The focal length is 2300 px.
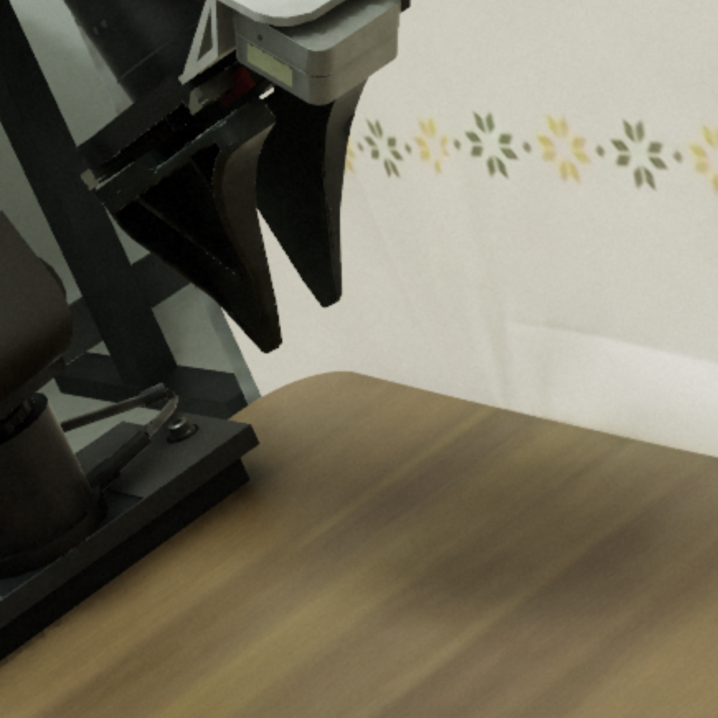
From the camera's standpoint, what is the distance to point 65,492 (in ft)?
3.34

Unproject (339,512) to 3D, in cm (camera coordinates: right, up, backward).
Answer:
(-0.9, -6.7, -100.5)

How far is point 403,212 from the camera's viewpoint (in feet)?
3.36

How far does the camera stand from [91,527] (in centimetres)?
102.3

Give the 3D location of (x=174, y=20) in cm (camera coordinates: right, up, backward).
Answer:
(-6.4, 11.6, -78.5)

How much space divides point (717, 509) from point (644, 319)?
93 millimetres

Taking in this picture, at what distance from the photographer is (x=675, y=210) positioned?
0.89 m

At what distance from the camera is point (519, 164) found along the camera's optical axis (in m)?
0.95

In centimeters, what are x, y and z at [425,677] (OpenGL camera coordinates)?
(2.4, -11.6, -85.0)

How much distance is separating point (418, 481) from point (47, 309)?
0.18m

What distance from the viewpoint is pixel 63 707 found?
0.94m

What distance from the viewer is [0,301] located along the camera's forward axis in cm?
97.3

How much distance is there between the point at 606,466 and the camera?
946 mm

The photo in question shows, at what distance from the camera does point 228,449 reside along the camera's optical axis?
3.474ft
